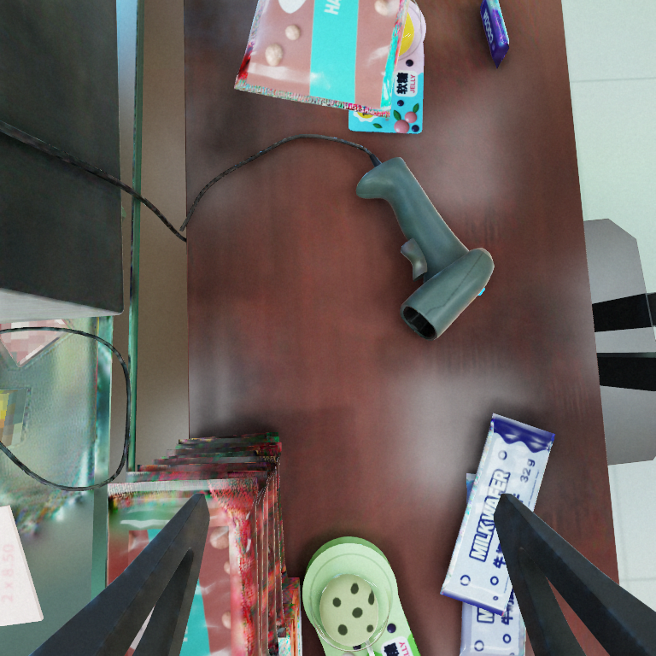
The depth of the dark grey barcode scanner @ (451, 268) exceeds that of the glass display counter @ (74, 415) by 54mm.
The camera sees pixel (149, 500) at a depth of 200mm.
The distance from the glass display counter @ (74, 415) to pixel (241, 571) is 146mm.
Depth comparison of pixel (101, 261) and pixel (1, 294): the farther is pixel (101, 261).
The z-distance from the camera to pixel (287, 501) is 319mm.
